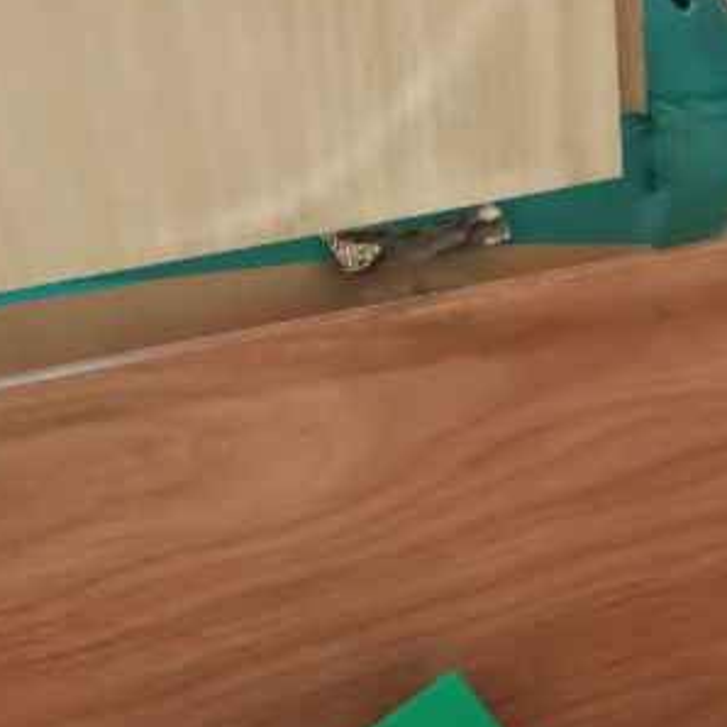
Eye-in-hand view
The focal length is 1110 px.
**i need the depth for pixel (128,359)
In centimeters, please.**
28.0

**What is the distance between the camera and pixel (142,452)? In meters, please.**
0.264

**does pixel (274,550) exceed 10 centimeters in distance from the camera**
Yep.

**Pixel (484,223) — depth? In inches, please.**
12.8

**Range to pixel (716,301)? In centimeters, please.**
28.0

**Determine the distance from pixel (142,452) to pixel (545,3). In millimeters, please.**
161

